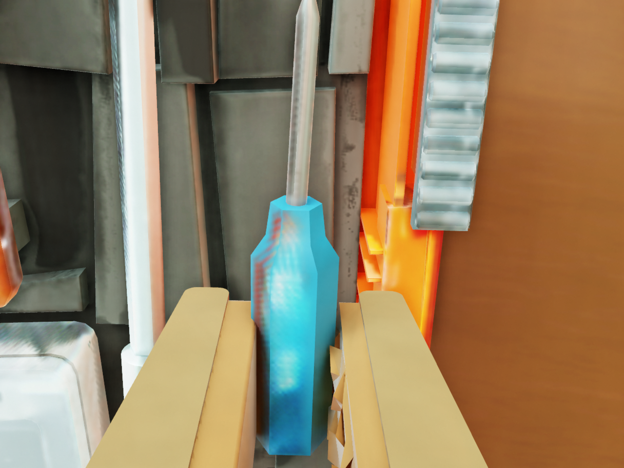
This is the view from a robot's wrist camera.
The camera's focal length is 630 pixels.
**Question:** How far is the fingertip position from the silver extension bar? Measure in inches. Answer in JSON.
**Answer:** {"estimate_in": 0.8}

